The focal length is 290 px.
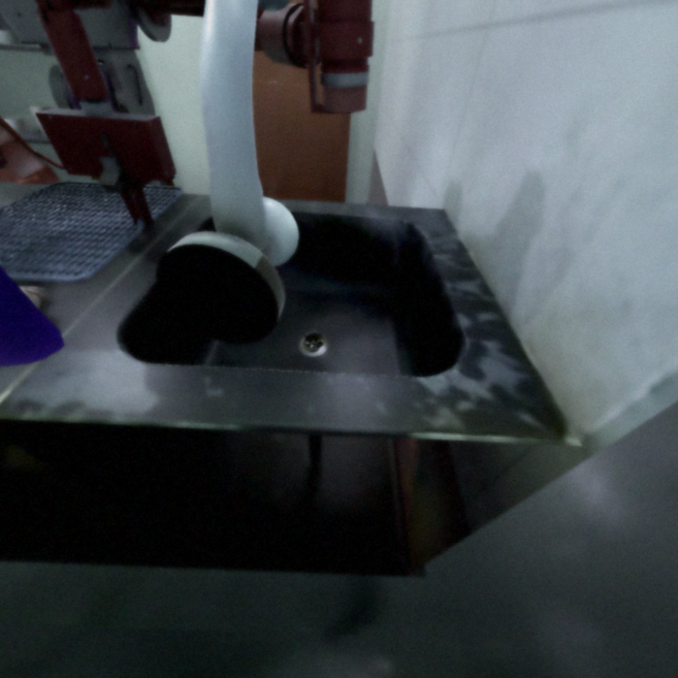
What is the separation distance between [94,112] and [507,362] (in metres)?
0.67

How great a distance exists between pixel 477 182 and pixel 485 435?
1.538 feet

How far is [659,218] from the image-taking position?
23.0 cm

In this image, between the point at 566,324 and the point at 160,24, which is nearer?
the point at 566,324

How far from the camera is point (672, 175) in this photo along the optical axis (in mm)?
222

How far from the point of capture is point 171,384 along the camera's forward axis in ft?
1.02

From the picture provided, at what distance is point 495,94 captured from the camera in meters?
0.49

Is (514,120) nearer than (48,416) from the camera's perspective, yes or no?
No

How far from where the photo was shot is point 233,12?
0.13 meters

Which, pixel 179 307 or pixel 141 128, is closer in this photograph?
pixel 179 307

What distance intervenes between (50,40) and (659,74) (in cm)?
66.1

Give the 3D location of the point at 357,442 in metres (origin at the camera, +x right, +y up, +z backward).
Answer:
(0.072, -0.407, -1.144)

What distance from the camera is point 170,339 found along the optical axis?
0.49 metres

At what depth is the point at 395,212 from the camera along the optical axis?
2.223 ft

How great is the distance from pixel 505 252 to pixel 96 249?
0.66 m

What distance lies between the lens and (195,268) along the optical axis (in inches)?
6.04

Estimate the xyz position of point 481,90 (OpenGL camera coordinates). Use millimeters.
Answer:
(264, 458, -544)
